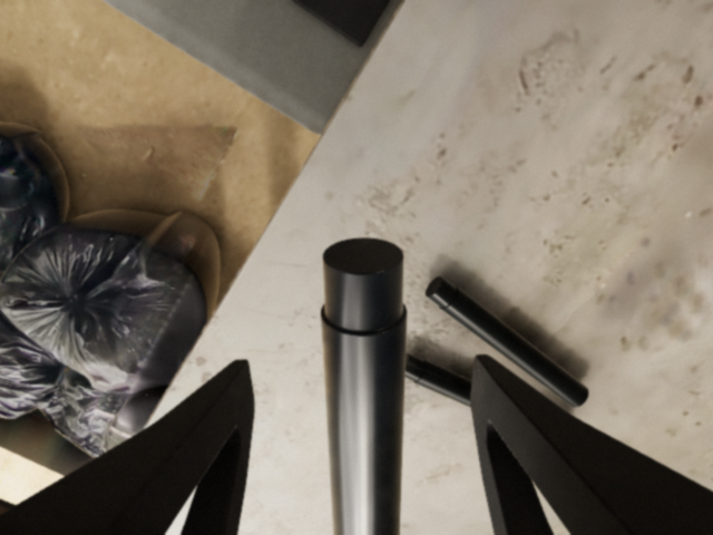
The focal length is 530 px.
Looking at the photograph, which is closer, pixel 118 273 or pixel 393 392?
pixel 393 392

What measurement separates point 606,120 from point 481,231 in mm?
90

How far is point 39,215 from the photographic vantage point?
0.929m

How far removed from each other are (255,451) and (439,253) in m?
0.216

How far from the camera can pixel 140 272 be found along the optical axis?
0.891 meters

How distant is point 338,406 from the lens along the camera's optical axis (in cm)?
10.9

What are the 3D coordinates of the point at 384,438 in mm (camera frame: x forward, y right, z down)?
(112, 6, 36)

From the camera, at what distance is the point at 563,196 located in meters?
0.307

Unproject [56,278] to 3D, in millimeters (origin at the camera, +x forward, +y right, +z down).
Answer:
(918, -520, 18)

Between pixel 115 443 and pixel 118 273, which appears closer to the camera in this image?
pixel 118 273

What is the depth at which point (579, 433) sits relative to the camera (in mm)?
75

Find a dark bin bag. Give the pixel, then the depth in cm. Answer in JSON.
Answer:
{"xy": [107, 317], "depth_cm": 92.2}

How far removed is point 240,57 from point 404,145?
0.483 meters

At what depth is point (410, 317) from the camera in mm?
349

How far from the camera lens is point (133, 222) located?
0.932 metres

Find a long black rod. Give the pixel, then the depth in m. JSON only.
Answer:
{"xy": [494, 336], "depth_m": 0.333}

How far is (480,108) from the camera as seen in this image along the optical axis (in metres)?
0.285

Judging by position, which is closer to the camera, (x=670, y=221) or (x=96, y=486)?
(x=96, y=486)

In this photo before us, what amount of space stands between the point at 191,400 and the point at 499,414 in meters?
0.055
